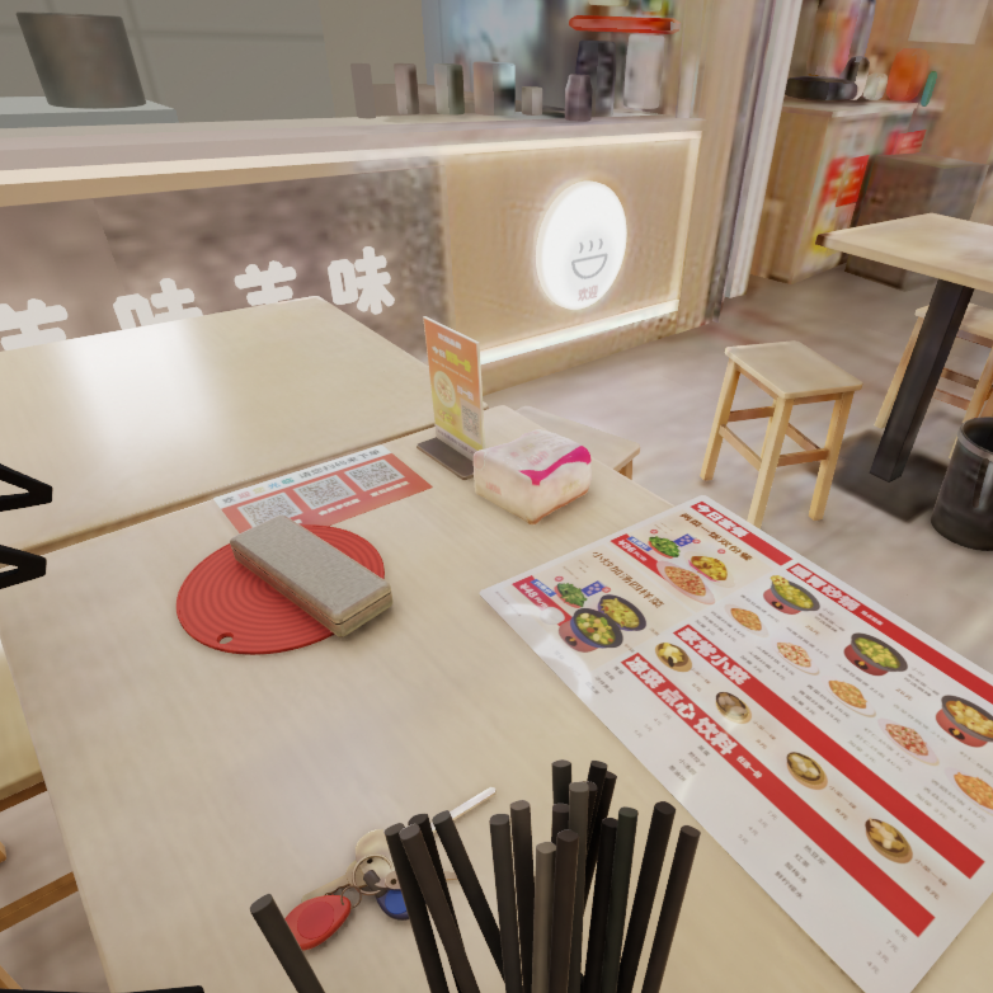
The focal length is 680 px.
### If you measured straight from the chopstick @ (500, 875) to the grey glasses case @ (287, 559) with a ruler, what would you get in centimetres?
46.0

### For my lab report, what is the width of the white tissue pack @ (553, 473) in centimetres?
12.6

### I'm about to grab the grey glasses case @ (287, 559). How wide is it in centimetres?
6.2

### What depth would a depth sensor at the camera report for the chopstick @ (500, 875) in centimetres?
22.6

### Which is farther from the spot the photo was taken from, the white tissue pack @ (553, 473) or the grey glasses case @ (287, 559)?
white tissue pack

